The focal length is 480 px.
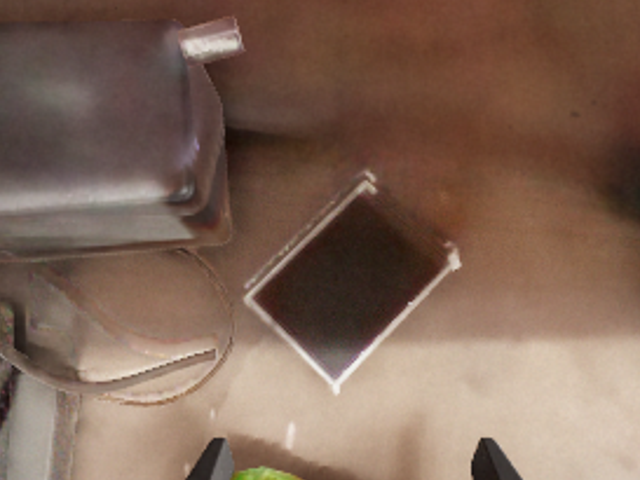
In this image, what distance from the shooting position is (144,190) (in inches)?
5.03

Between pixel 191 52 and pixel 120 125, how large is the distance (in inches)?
1.05

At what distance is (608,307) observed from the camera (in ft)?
0.493

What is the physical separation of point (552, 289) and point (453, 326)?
3.5 centimetres

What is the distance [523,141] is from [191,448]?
0.152 m

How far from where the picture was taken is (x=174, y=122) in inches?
5.23

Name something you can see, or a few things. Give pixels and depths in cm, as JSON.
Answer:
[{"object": "black screen", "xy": [352, 279], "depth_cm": 15.6}, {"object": "power brick", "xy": [113, 99], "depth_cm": 13.6}]

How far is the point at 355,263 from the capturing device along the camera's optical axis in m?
0.157

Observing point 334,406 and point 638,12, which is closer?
point 334,406

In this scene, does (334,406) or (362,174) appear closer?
(334,406)

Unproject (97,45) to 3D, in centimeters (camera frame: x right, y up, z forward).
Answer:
(-6.1, 5.3, 14.2)

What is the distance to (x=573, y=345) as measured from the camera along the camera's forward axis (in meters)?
0.148

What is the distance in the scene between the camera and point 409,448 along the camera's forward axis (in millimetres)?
142

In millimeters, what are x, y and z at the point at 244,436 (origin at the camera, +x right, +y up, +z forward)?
(-23, -63, 147)

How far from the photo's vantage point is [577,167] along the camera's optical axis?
0.165 metres

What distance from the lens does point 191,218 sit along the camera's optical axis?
140 millimetres

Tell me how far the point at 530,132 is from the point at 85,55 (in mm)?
143
